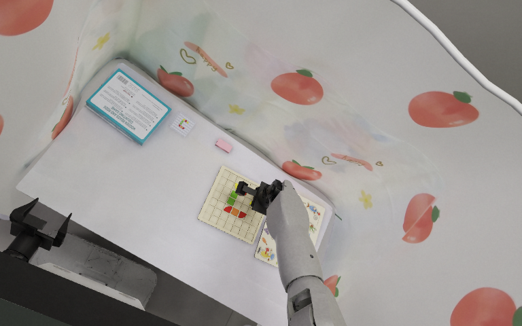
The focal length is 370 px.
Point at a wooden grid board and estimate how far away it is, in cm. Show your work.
Location: (211, 206)
Opposite edges: (209, 192), (263, 217)
Span in the image = √((263 − 209)² + (217 − 192)²) = 60 px
Real span ≈ 22.1 cm
Distance from the camera = focal length × real span ÷ span in the image = 370 × 22.1 ÷ 60 = 136.3 cm
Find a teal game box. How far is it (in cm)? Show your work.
Location: (122, 106)
Opposite edges: (101, 85), (156, 128)
Span in the image = √((156 − 101)² + (128 − 85)²) = 70 px
Real span ≈ 22.2 cm
Distance from the camera = focal length × real span ÷ span in the image = 370 × 22.2 ÷ 70 = 117.3 cm
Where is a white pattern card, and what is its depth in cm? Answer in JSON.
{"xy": [186, 125], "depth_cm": 132.4}
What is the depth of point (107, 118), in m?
1.21
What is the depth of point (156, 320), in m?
0.26
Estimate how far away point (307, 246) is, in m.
0.91
